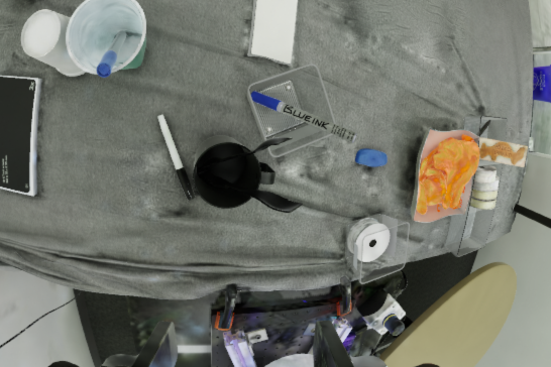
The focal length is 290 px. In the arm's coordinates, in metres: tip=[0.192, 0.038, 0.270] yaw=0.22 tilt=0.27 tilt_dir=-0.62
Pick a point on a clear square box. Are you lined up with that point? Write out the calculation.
Clear square box: pixel (362, 272)
Where the gripper would land: (210, 183)
Offset right in the image ~ 0.265 m
Offset up in the image ~ -0.190 m
Image right, in the arm's axes = (cos(yaw), sin(yaw)) = (cos(0.22), sin(0.22)) = (0.976, 0.218)
Image up, in the arm's axes = (-sin(yaw), cos(yaw)) = (-0.218, 0.976)
Move = offset right * image right + offset up * image up = 0.265 * (0.976, 0.218) + (-0.190) * (-0.218, 0.976) = (0.300, -0.128) m
New position = tip + move = (0.192, 0.038) + (0.300, -0.128) = (0.492, -0.090) m
Distance to move = sqrt(0.300**2 + (-0.128)**2) = 0.326 m
Lined up (within 0.02 m)? 0.326 >= 0.02, so no
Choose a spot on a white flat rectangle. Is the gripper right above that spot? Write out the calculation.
White flat rectangle: pixel (268, 1)
Where the gripper would land: (210, 183)
Offset right in the image ~ 0.092 m
Offset up in the image ~ 0.267 m
Image right, in the arm's axes = (cos(yaw), sin(yaw)) = (cos(0.22), sin(0.22)) = (0.976, 0.218)
Image up, in the arm's axes = (-sin(yaw), cos(yaw)) = (-0.218, 0.976)
Move = offset right * image right + offset up * image up = 0.092 * (0.976, 0.218) + 0.267 * (-0.218, 0.976) = (0.032, 0.281) m
New position = tip + move = (0.192, 0.038) + (0.032, 0.281) = (0.224, 0.319) m
Distance to move = sqrt(0.032**2 + 0.281**2) = 0.283 m
Lined up (within 0.02 m)? 0.283 >= 0.02, so no
